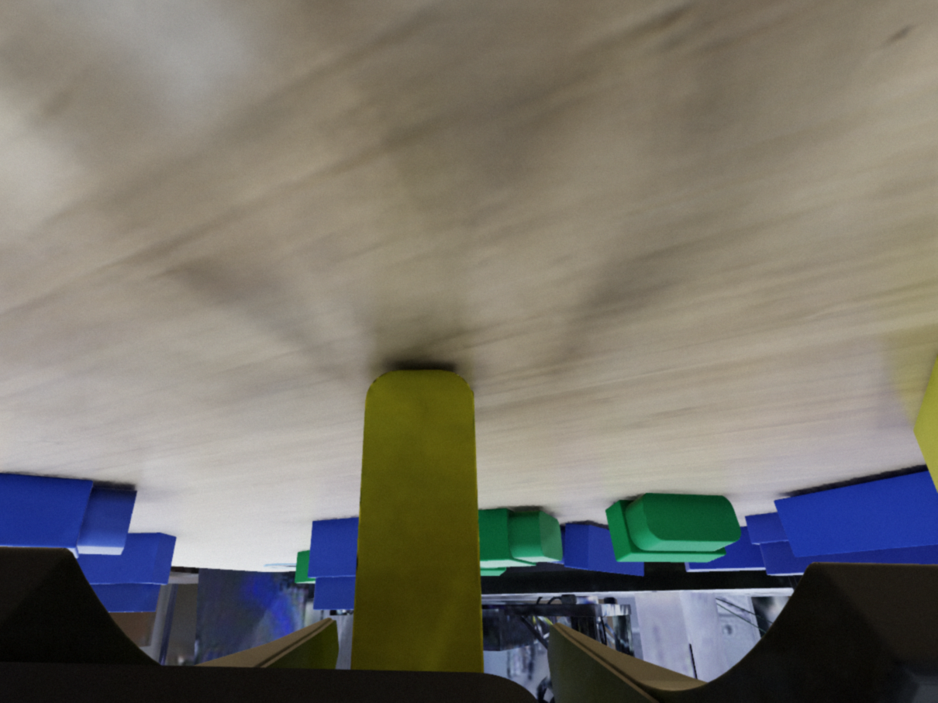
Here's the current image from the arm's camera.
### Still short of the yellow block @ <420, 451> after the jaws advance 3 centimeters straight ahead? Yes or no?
No

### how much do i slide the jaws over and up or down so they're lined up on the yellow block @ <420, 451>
Left: 0.6 centimeters; up: 5.0 centimeters

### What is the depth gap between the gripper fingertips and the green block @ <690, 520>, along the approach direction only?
15.0 centimeters

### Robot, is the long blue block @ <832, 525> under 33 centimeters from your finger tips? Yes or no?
Yes

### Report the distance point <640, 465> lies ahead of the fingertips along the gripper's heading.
11.3 centimeters

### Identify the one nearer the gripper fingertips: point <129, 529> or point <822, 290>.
Point <822, 290>

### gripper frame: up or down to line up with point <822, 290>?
Up

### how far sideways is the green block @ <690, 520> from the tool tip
Right: 13.8 centimeters

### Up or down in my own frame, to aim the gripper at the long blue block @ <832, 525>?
Down

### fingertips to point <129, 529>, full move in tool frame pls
Left: 25.4 centimeters; down: 18.6 centimeters; forward: 24.1 centimeters

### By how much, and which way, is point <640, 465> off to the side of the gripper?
Right: 9.0 centimeters

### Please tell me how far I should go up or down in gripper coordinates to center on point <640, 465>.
Down: 2.7 centimeters

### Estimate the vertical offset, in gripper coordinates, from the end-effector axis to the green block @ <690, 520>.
Down: 9.1 centimeters

